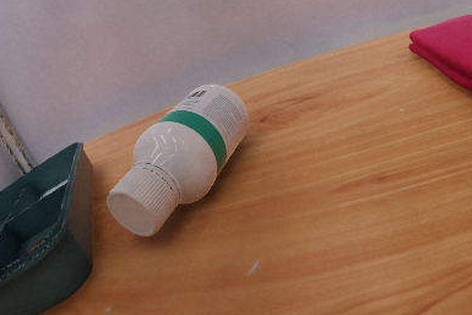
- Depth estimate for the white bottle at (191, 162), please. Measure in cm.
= 14.3
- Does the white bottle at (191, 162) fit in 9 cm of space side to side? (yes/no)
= yes
